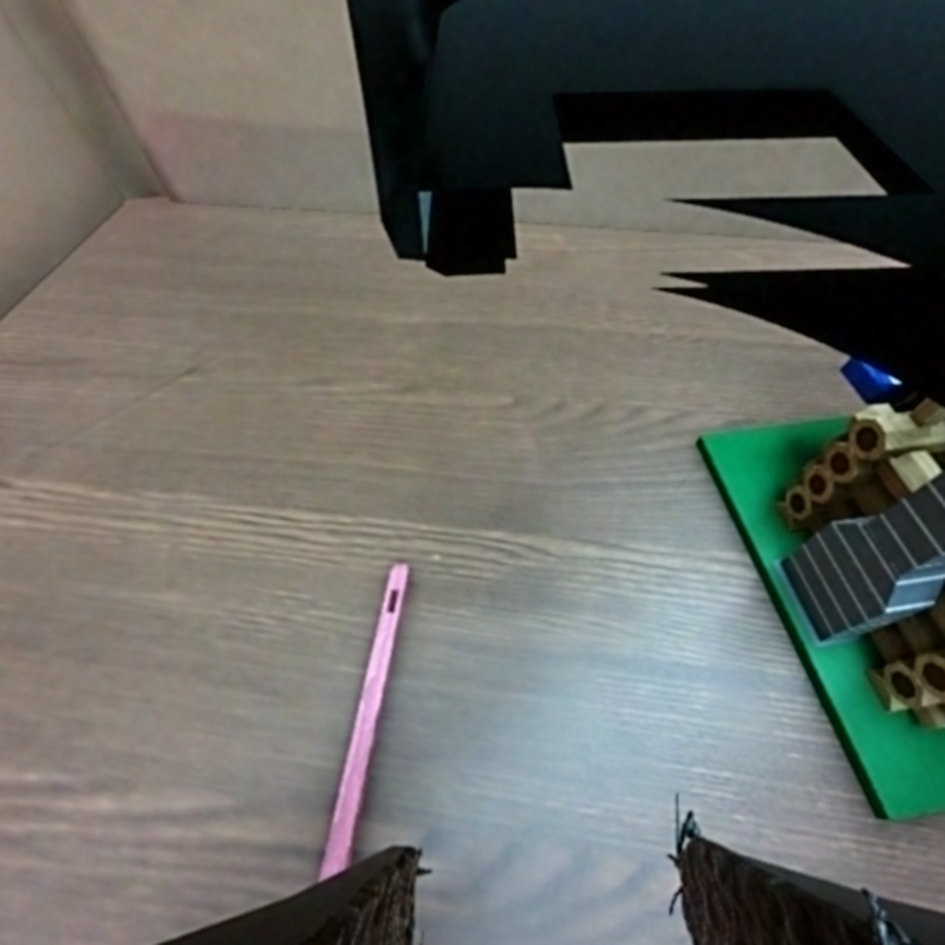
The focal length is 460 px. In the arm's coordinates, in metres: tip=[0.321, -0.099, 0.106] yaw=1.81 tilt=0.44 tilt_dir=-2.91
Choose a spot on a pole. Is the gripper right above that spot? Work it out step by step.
Pole: at (387, 626)
Spot straight below the gripper: (517, 819)
Offset right in the picture ≈ -0.071 m
Offset up in the picture ≈ 0.089 m
Picture right, in the arm's axes = (cos(yaw), sin(yaw)) = (cos(1.81), sin(1.81)) = (-0.237, 0.972)
Picture up, in the arm's axes = (-sin(yaw), cos(yaw)) = (-0.972, -0.237)
Move = offset right × picture right + offset up × picture up = -0.071 × (-0.237, 0.972) + 0.089 × (-0.972, -0.237) = (-0.070, -0.090) m
Goal = tip + move = (0.321, -0.099) + (-0.070, -0.090) = (0.251, -0.189) m
Length of the move = √((-0.070)² + (-0.090)²) = 0.114 m
Lined up (within 0.02 m)? 0.114 ≥ 0.02, so no
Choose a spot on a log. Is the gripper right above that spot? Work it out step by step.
Log: at (930, 419)
Spot straight below the gripper: (517, 819)
Offset right in the picture ≈ 0.188 m
Offset up in the picture ≈ 0.155 m
Picture right, in the arm's axes = (cos(yaw), sin(yaw)) = (cos(1.81), sin(1.81)) = (-0.237, 0.972)
Picture up, in the arm's axes = (-sin(yaw), cos(yaw)) = (-0.972, -0.237)
Move = offset right × picture right + offset up × picture up = 0.188 × (-0.237, 0.972) + 0.155 × (-0.972, -0.237) = (-0.195, 0.146) m
Goal = tip + move = (0.321, -0.099) + (-0.195, 0.146) = (0.126, 0.047) m
Length of the move = √((-0.195)² + 0.146²) = 0.244 m
Lined up (within 0.02 m)? 0.244 ≥ 0.02, so no
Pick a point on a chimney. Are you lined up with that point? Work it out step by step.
Chimney: at (902, 562)
Spot straight below the gripper: (517, 819)
Offset right in the picture ≈ 0.166 m
Offset up in the picture ≈ 0.094 m
Picture right, in the arm's axes = (cos(yaw), sin(yaw)) = (cos(1.81), sin(1.81)) = (-0.237, 0.972)
Picture up, in the arm's axes = (-sin(yaw), cos(yaw)) = (-0.972, -0.237)
Move = offset right × picture right + offset up × picture up = 0.166 × (-0.237, 0.972) + 0.094 × (-0.972, -0.237) = (-0.131, 0.139) m
Goal = tip + move = (0.321, -0.099) + (-0.131, 0.139) = (0.190, 0.040) m
Length of the move = √((-0.131)² + 0.139²) = 0.191 m
Lined up (within 0.02 m)? 0.191 ≥ 0.02, so no
